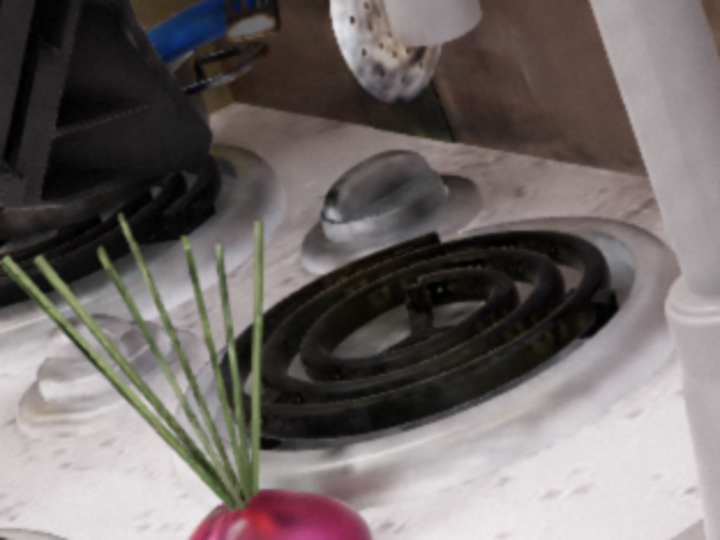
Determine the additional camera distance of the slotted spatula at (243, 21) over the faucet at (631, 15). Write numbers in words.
Thirty-five centimetres.
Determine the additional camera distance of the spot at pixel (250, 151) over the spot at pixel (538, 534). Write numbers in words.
Twenty-eight centimetres.
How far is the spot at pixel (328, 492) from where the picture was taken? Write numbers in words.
Seventy-one centimetres.
